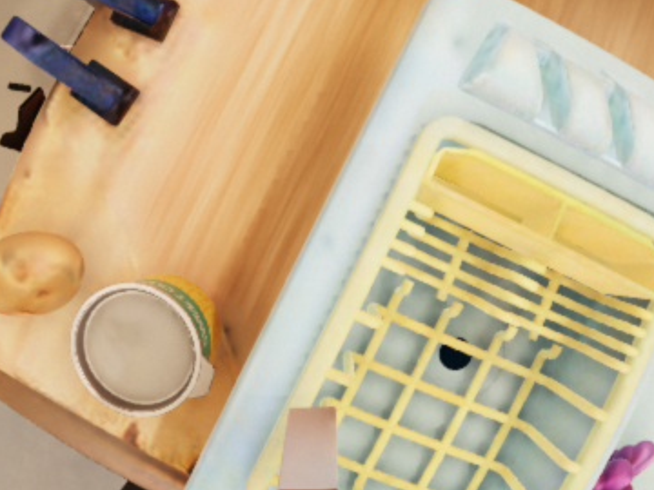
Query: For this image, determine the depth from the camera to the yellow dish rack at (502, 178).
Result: About 22.5 centimeters.
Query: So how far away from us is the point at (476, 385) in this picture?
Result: It's about 27.2 centimeters away.
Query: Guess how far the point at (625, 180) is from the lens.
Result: I'd estimate 22.4 centimeters.
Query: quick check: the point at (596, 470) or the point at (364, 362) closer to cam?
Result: Looks like the point at (596, 470).
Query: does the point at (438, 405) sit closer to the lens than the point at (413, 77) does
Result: No.
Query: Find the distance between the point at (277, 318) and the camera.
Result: Its depth is about 22.6 centimeters.
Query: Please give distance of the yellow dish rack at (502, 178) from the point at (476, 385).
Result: roughly 10.4 centimeters
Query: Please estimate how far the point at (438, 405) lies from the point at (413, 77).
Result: 15.7 centimeters or so.
